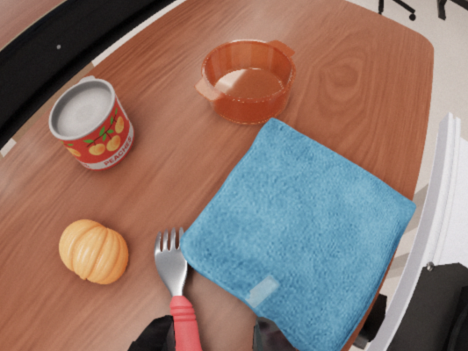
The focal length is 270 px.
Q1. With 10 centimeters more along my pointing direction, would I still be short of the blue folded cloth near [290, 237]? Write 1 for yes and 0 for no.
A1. 0

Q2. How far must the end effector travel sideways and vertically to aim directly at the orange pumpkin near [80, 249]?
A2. Pointing the fingers straight at the orange pumpkin near [80, 249] calls for a shift of 9.6 centimeters left and 2.9 centimeters up.

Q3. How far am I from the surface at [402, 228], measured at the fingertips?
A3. Measured at the fingertips, my distance to the surface at [402, 228] is 16.3 centimeters.

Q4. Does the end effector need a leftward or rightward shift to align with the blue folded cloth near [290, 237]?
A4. In the photo, the blue folded cloth near [290, 237] is found to the right of the gripper.

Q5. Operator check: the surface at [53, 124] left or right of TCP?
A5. In the photo, the surface at [53, 124] is found to the left of the gripper.

